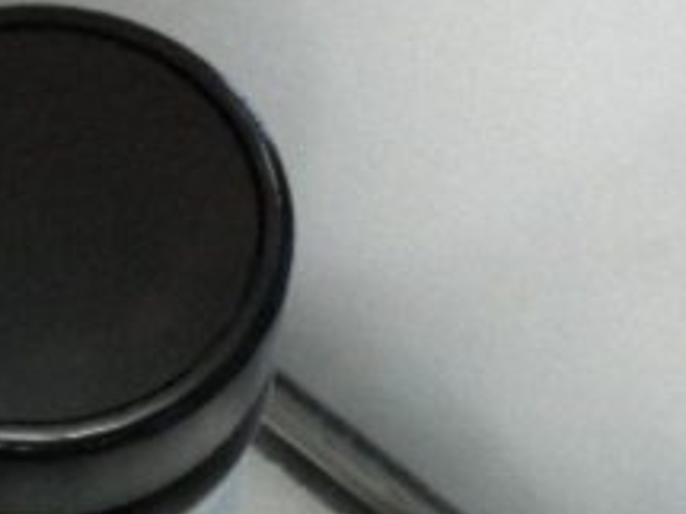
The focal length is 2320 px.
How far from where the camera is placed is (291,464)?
0.994ft

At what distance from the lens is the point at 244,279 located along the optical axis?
194 mm

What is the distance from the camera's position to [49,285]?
191 mm

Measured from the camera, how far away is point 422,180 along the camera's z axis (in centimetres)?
29.6

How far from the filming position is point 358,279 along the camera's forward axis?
11.53 inches

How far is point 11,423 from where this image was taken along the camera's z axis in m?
0.185
